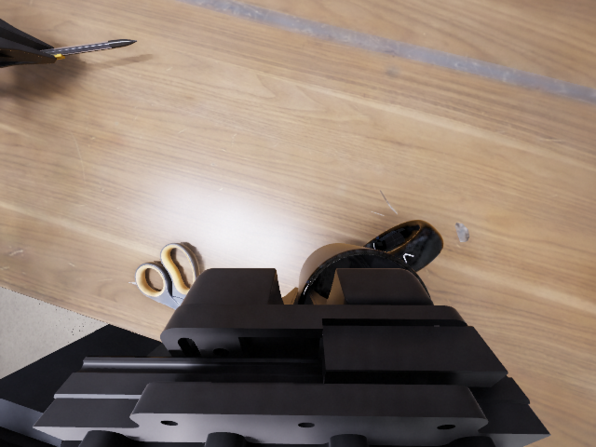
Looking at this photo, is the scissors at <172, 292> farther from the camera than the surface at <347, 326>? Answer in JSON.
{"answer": true}
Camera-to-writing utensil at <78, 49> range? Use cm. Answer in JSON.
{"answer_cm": 24.2}
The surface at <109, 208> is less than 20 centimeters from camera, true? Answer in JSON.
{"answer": false}
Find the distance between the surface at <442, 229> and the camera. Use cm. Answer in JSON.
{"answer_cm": 25.7}
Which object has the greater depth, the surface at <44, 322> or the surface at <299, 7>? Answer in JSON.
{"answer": "surface at <44, 322>"}
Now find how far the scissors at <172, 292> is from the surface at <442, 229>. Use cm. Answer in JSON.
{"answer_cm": 36.3}
